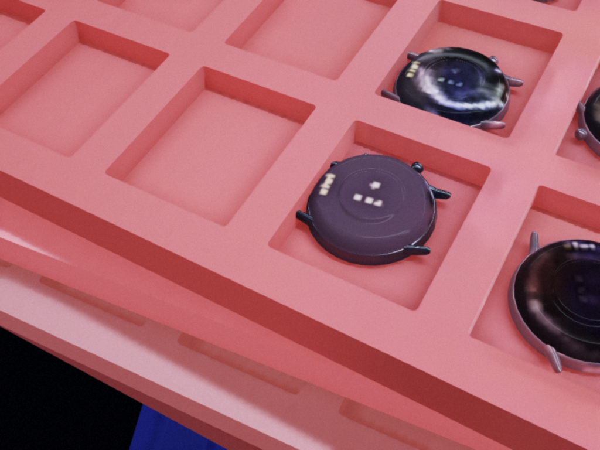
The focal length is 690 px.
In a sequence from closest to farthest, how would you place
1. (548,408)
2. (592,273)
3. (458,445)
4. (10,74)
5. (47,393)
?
(548,408) < (592,273) < (458,445) < (10,74) < (47,393)

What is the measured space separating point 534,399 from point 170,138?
16.1 cm

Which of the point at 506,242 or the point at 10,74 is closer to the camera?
the point at 506,242

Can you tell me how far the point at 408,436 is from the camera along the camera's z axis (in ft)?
0.82

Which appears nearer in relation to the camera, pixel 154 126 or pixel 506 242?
pixel 506 242

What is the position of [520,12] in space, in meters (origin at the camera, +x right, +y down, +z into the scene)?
(0.089, -0.086, 0.282)

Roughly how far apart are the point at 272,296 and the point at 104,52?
15.3 centimetres

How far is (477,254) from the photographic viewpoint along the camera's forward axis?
21.6 centimetres

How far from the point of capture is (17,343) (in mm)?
704

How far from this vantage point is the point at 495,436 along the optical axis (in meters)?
0.20

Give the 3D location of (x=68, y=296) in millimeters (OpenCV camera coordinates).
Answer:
(-94, 29, 283)

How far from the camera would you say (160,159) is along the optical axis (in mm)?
263

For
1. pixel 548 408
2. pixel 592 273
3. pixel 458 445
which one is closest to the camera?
pixel 548 408

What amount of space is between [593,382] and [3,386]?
24.26 inches

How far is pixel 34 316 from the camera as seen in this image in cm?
27.9

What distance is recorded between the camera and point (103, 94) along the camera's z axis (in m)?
0.29

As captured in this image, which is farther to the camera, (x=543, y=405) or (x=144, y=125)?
(x=144, y=125)

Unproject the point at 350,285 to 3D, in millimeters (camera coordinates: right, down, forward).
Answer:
(15, 18, 212)

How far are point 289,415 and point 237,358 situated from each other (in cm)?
3.7

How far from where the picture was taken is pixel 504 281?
22.2 cm

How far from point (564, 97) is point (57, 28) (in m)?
0.21

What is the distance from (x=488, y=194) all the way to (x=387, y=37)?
0.09 metres

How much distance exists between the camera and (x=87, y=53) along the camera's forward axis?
0.994 ft
